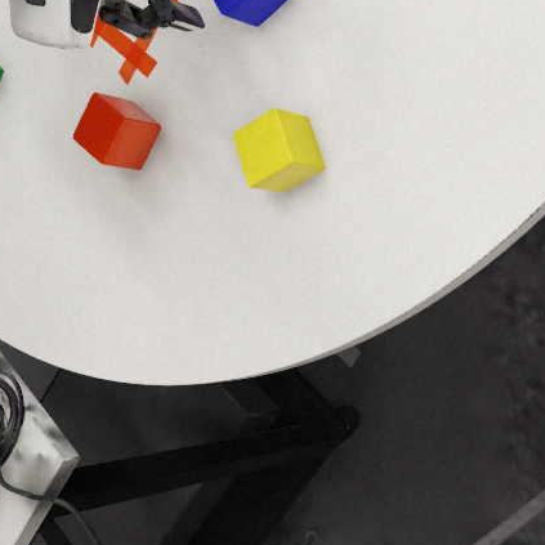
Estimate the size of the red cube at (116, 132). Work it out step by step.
Physical span ~ 6.9 cm
Edges: (82, 115), (151, 150)
Apparent span = sqrt((151 - 82)**2 + (150 - 115)**2) = 77 px
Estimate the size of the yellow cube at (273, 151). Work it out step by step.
Physical span ~ 6.6 cm
Edges: (241, 162), (315, 138)
Apparent span = sqrt((315 - 241)**2 + (162 - 138)**2) = 78 px
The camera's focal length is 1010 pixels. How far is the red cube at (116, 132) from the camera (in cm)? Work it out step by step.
Distance from the camera = focal length * physical span / apparent span = 1010 * 6.9 / 77 = 90.5 cm
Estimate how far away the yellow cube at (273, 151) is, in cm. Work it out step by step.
Distance from the camera = focal length * physical span / apparent span = 1010 * 6.6 / 78 = 85.5 cm
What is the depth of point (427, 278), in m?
0.790
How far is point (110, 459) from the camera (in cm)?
172.1
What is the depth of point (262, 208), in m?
0.877
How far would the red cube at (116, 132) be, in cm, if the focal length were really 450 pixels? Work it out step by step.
Distance from the camera = focal length * physical span / apparent span = 450 * 6.9 / 77 = 40.3 cm
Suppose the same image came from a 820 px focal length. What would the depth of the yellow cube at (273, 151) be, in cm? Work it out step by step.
Distance from the camera = focal length * physical span / apparent span = 820 * 6.6 / 78 = 69.4 cm
